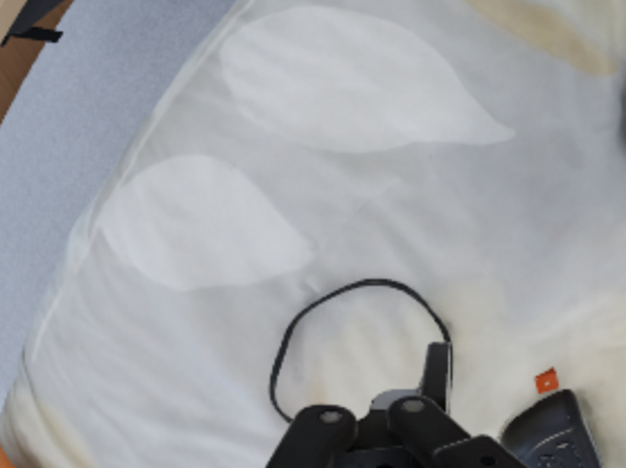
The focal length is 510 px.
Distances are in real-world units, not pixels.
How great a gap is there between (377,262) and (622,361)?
0.180m

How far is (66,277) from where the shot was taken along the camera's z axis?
1.349 feet

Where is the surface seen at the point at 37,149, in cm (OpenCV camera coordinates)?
(-73.3, -22.1, 121.0)

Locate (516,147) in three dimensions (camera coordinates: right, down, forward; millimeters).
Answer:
(120, -54, 287)

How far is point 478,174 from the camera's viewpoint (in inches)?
11.74

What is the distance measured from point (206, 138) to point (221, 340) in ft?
0.456

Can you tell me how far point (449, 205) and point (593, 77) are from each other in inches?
4.65

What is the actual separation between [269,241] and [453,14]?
0.610 feet

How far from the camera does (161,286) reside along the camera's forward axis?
1.193 feet

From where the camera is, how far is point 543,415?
0.300 metres

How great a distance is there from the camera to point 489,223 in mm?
302

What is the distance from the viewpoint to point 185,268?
355mm

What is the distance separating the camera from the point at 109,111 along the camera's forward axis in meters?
1.128

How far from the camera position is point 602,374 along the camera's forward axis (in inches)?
11.73

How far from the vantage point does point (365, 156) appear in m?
0.312

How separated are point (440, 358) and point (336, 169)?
195 mm

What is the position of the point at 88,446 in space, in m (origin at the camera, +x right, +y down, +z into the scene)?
(-0.224, 0.188, 0.430)
